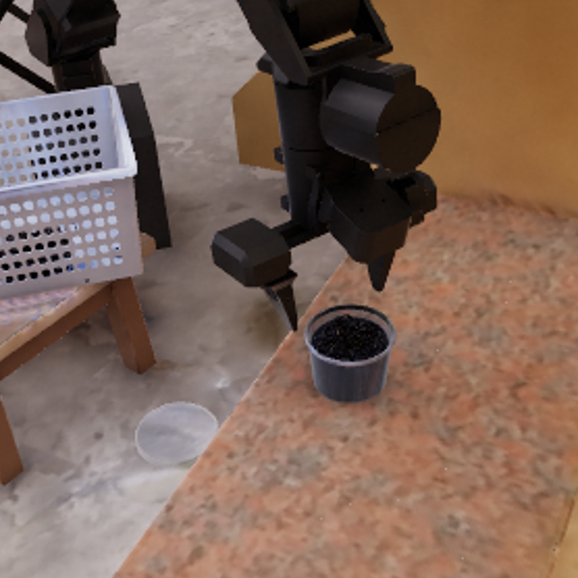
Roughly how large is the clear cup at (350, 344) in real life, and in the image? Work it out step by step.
Real size ≈ 9.1 cm
Endpoints: (350, 304), (350, 403)
Apparent size = 403 - 304 = 99 px
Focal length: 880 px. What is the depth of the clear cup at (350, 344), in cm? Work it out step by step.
Distance from the camera = focal length · real size / apparent size = 880 · 9.1 / 99 = 80.9 cm
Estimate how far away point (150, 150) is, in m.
1.008
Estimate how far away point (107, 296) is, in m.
0.854
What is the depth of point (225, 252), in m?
0.669
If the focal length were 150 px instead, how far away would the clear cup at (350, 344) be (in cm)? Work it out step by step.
Distance from the camera = focal length · real size / apparent size = 150 · 9.1 / 99 = 13.8 cm
